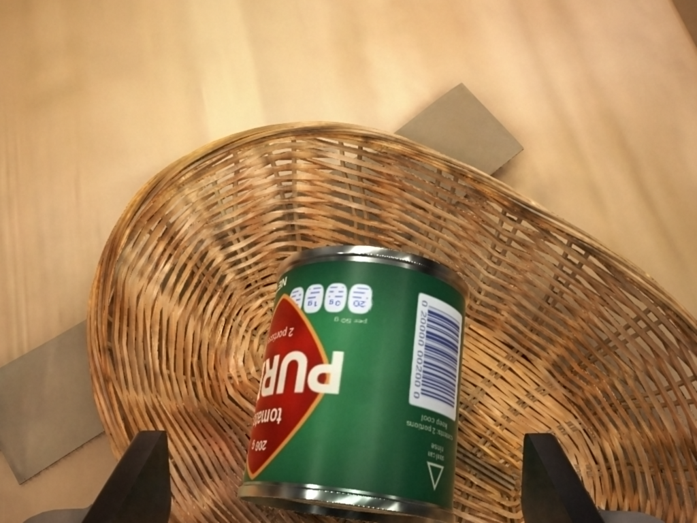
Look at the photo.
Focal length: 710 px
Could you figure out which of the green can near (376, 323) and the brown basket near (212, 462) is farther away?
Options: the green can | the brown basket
the brown basket
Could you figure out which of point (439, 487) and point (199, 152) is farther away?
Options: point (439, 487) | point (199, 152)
point (199, 152)
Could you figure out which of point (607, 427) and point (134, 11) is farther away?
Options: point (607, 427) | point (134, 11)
point (134, 11)
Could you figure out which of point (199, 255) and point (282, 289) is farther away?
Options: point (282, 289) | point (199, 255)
point (199, 255)
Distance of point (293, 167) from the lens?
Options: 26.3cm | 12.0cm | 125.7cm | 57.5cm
26.3cm
